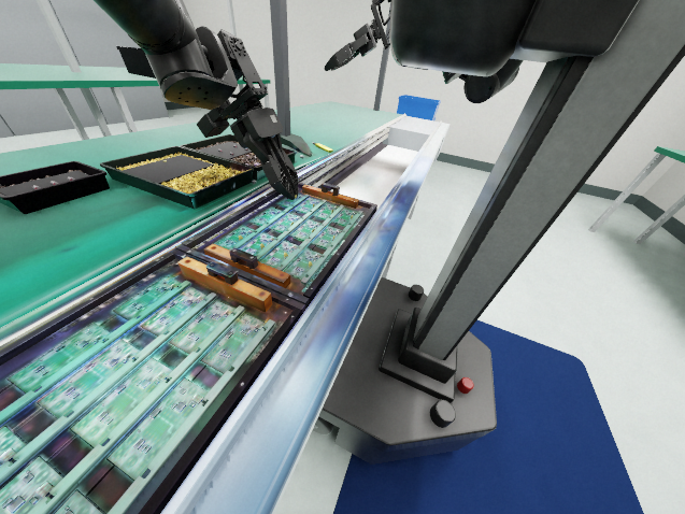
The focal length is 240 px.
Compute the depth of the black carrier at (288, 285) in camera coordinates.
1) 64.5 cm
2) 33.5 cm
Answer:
2)
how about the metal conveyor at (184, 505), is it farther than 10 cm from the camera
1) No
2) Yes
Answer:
2)
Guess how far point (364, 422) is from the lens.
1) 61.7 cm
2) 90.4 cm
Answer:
1)
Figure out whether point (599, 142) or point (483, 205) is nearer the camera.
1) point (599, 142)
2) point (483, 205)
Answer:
1)
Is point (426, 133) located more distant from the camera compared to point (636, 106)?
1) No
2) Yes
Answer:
2)
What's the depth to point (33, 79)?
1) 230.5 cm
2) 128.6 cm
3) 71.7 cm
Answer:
2)
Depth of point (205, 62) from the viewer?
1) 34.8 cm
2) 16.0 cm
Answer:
1)
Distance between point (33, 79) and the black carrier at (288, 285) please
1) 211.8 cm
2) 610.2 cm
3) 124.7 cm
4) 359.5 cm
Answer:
1)
